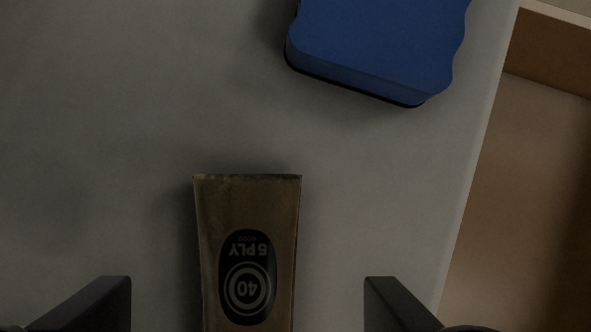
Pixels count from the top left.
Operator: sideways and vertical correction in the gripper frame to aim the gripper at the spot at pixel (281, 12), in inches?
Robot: Right by 0.3in; up by 3.5in
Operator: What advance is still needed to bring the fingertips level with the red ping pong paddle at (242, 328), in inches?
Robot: 0.7in
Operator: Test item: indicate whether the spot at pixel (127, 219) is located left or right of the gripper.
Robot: Left
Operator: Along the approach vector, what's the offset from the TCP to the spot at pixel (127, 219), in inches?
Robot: 1.6in
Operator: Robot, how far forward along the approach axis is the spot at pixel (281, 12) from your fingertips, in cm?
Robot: 4.8cm
